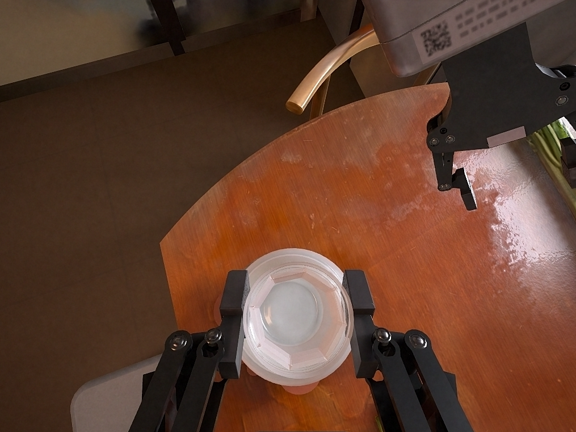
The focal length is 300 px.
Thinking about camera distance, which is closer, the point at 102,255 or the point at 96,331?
the point at 96,331

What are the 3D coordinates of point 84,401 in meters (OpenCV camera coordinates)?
(-0.560, 0.511, 0.821)

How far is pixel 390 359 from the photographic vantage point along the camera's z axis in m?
0.08

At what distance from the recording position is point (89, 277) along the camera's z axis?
3.865ft

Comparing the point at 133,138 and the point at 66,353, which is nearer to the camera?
the point at 66,353

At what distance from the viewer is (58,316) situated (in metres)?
1.13

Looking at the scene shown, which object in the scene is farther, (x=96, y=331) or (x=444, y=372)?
(x=96, y=331)

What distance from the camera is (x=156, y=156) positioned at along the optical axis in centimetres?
133.6

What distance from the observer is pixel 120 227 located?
1.24m

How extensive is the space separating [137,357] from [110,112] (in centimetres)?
108.5

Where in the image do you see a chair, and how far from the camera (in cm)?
(295, 105), 58.2 cm

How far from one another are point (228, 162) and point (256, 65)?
54.5 cm

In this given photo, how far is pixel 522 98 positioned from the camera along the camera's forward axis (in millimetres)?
182

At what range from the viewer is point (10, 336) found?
1.11 m

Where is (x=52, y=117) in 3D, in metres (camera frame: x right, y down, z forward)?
(-1.097, -0.460, 1.389)

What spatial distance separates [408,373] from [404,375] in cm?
1.6

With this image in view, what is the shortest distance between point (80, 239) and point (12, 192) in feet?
1.27

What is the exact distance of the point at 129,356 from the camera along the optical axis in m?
1.10
